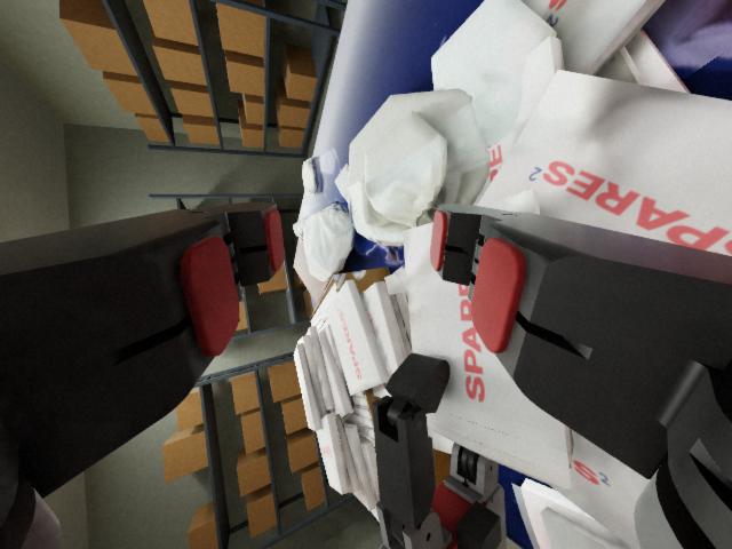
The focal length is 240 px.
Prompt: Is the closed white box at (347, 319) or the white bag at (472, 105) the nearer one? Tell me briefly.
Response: the white bag

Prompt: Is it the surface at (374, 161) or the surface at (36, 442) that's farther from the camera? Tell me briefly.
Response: The surface at (374, 161) is farther.

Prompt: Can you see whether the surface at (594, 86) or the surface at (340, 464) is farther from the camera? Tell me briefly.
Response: The surface at (340, 464), it's more distant.

